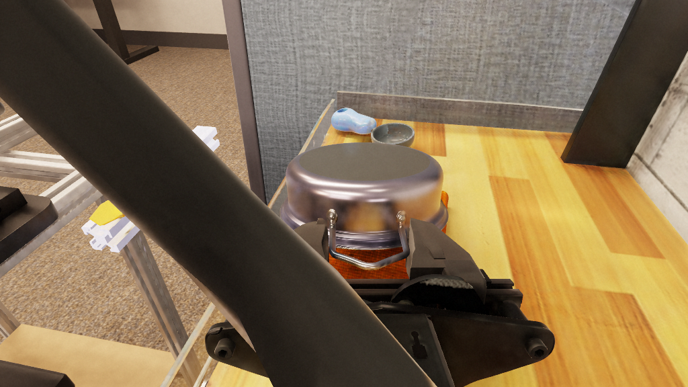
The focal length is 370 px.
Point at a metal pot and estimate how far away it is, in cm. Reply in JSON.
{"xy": [330, 185], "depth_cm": 17.2}
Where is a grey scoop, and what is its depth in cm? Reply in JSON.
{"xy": [342, 122], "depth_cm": 32.9}
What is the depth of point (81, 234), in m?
1.012
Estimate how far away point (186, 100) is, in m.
1.813
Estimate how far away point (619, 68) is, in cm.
25.1
